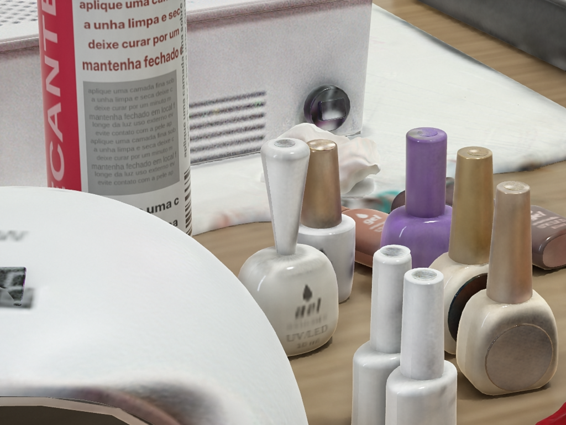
- Does the large white polish bottle at x=288, y=303 lie farther from the camera than pixel x=523, y=132?
Options: No | Yes
- No
- Which is the more faraway one, pixel x=539, y=135 or the cream polish bottle at x=508, y=360?
Options: the cream polish bottle at x=508, y=360 | pixel x=539, y=135
- pixel x=539, y=135
- Determine whether pixel x=151, y=328 is positioned farther from the camera than pixel x=80, y=135.
Options: No | Yes
- No
- Measure the straight-line distance from pixel x=539, y=135 to the large white polish bottle at x=288, y=303.
Options: 10.3 inches | 3.1 inches | 1.7 inches | 5.7 inches
- 10.3 inches
- What's the as-the-crow-flies distance from the cream polish bottle at x=508, y=360 to pixel x=80, y=135?
Options: 14.9 inches | 10.6 inches | 7.6 inches
- 7.6 inches
- Measured from the camera, is pixel x=382, y=57 farther than pixel x=83, y=20?
Options: Yes | No
- Yes
- How far is pixel x=537, y=137 from where the picture was taken?
Options: 39.5 inches | 26.8 inches
- 39.5 inches
- distance pixel x=537, y=137 and pixel x=83, y=20
Options: 22.5 inches | 11.6 inches
- 11.6 inches
